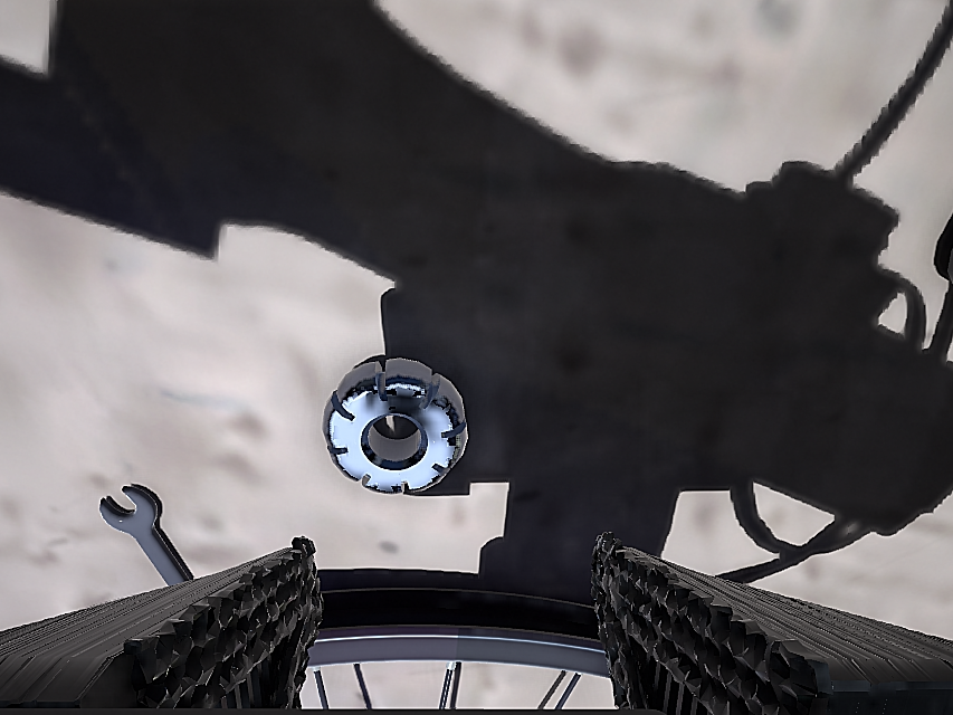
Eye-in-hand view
* **alignment offset from the gripper's centerline to the bicycle wheel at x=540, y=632:** right: 2.6 centimeters and down: 5.5 centimeters
* **forward fingertip travel left to the open-ended spanner:** 6.5 centimeters
* **the notched metal ring relative offset (hand frame):** left: 0.6 centimeters, up: 2.4 centimeters and forward: 4.7 centimeters
* **the open-ended spanner sideways correction:** left: 9.5 centimeters
* **sideways alignment to point x=550, y=238:** right: 2.3 centimeters
* **sideways offset of point x=229, y=32 from fingertips:** left: 4.9 centimeters
* **remaining stroke from the jaw tips to the bicycle wheel:** 5.4 centimeters
* **point x=550, y=238 height off gripper centerline, wrist view:** up: 6.2 centimeters
